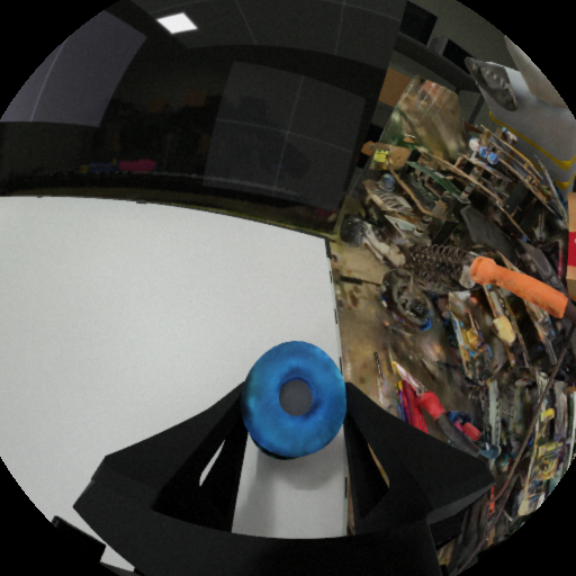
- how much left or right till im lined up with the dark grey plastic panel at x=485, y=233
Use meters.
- 0.254 m to the right.
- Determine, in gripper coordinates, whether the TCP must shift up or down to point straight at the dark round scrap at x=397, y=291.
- Down.
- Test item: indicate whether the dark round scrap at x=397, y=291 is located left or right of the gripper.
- Right.
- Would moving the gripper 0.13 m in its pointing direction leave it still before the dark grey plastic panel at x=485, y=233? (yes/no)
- Yes.
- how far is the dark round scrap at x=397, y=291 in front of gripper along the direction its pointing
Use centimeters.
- 19.9 cm.
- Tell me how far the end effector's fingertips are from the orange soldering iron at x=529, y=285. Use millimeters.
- 205 mm.
